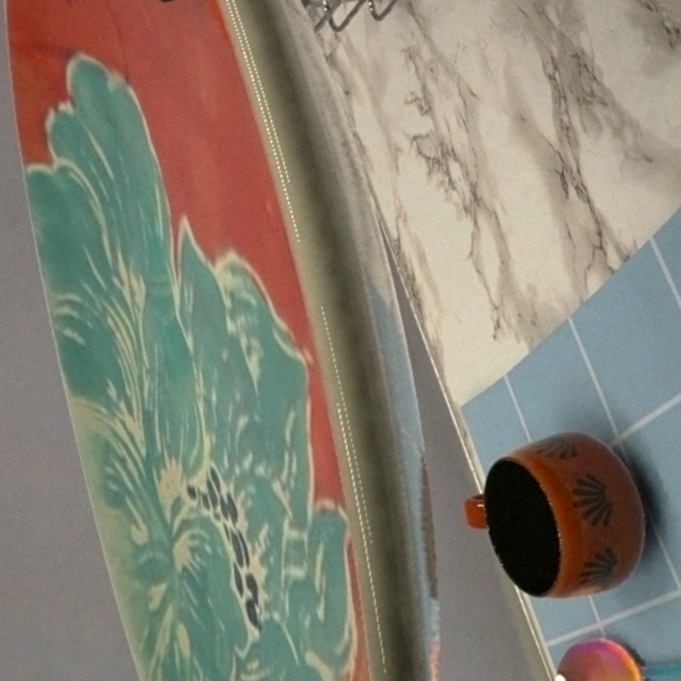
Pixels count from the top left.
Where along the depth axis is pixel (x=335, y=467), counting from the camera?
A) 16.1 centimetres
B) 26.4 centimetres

A

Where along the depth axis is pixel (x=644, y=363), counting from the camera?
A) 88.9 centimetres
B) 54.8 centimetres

B

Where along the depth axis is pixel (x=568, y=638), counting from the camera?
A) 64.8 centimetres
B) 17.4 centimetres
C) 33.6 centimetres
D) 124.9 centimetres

A

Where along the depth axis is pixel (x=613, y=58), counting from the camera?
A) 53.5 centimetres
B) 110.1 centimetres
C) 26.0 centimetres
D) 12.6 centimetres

A

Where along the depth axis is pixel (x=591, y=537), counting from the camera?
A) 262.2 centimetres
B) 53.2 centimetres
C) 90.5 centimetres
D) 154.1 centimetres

B

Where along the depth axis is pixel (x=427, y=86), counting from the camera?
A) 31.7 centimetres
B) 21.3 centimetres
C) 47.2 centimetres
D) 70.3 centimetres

D

